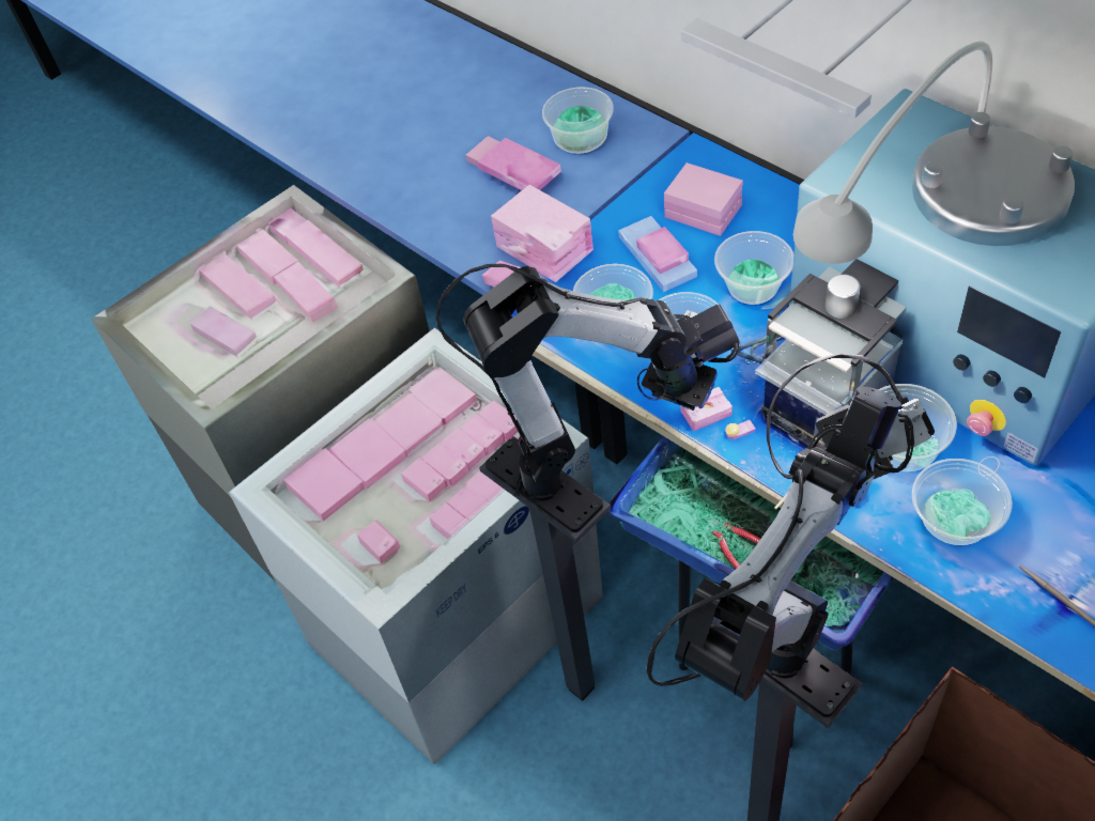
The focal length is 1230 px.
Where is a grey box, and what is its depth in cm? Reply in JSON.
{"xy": [474, 684], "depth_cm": 240.0}
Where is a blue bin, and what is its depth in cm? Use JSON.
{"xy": [630, 494], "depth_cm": 201.7}
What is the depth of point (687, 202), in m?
2.230
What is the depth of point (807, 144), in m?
2.283
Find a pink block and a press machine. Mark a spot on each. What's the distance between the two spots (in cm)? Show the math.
Pink block: at (708, 199), depth: about 222.2 cm
Press machine: at (845, 313), depth: about 177.6 cm
Difference in the image plane: about 27.9 cm
Depth difference = 222.2 - 177.6 = 44.6 cm
Straight-line distance = sqrt(difference in the image plane^2 + depth difference^2) = sqrt(27.9^2 + 44.6^2) = 52.6 cm
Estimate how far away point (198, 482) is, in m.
2.700
